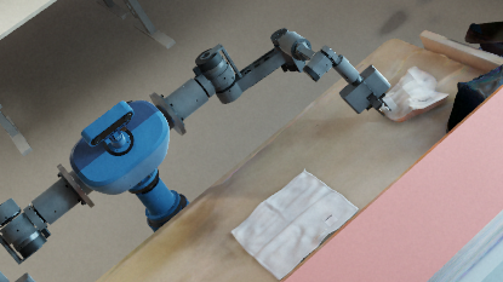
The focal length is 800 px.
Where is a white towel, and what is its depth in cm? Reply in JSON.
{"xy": [275, 219], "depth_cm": 240.3}
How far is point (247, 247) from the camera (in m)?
2.357
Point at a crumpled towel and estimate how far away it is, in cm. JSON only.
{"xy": [401, 96], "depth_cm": 256.2}
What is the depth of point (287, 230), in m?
2.330
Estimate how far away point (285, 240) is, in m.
2.315
